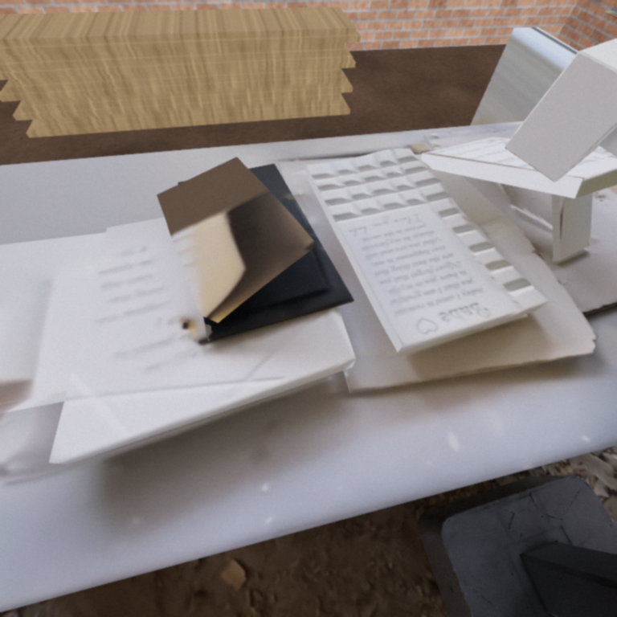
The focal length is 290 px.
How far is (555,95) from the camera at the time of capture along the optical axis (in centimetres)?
14.6

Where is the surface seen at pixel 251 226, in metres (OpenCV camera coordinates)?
(-0.050, -0.071, 0.255)

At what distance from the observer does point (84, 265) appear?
28.7cm

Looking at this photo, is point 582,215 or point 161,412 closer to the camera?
point 161,412

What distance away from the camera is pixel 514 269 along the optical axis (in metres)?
0.286

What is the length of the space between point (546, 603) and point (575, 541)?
0.623ft

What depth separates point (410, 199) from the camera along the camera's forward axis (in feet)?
1.139

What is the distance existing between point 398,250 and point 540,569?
37.70 inches

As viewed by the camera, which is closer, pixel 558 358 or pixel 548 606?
pixel 558 358

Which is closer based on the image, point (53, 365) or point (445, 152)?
point (53, 365)

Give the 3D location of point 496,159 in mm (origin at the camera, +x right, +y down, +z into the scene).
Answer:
(211, -167, 330)

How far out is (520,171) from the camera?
0.295 metres

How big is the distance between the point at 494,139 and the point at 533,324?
0.286m

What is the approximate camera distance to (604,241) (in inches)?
13.75

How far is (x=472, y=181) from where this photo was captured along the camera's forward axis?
401mm

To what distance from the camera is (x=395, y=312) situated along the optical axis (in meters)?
0.258

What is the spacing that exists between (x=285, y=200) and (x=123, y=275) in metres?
0.180
